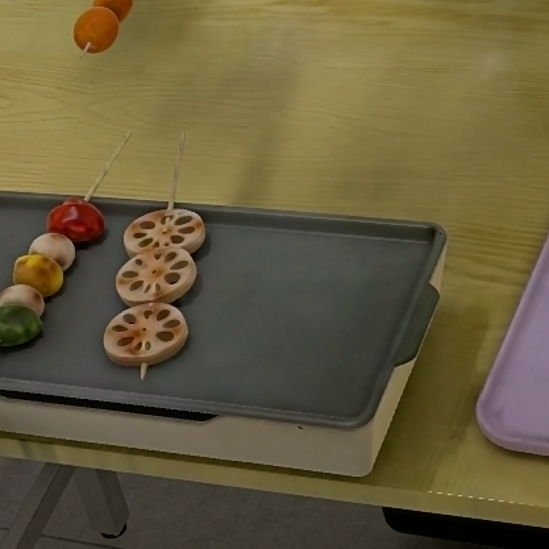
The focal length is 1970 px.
Pixel (325, 299) sits 1.30m from the camera.
Of the mixed vegetable skewer at (69, 227) and pixel (83, 481), the shallower in depth is the mixed vegetable skewer at (69, 227).
Measured point to point, pixel (83, 481) and pixel (358, 95) are 0.80m apart.
Pixel (358, 95) has a depth from the camera of 1.58m.
Comparing how far pixel (29, 527) and pixel (42, 290) are from the camera, the nearer is pixel (42, 290).
Straight-line distance, pixel (8, 175) to pixel (29, 527): 0.61m.
Between pixel (300, 216) and the mixed vegetable skewer at (69, 227), the distance is 0.16m.
In this image, the depth of pixel (300, 216) is roughly 1.35m.
